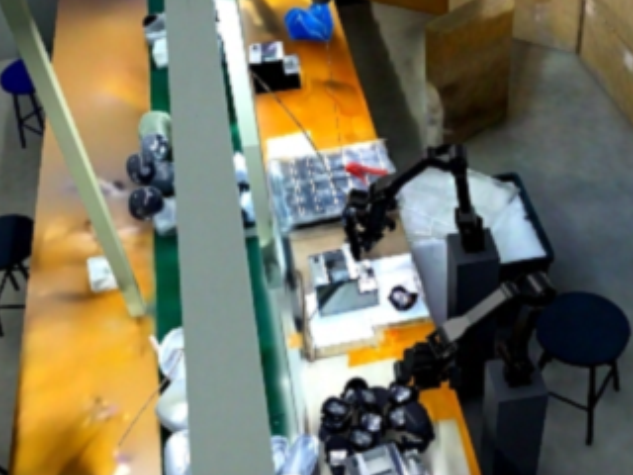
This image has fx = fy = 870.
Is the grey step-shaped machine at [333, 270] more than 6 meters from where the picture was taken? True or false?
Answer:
False.
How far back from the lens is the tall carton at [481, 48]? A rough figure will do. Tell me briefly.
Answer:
It's roughly 4.0 meters from the lens.
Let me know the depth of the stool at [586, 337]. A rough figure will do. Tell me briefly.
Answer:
Its depth is about 2.9 meters.
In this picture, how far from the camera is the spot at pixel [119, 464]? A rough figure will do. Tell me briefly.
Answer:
2.4 meters from the camera.
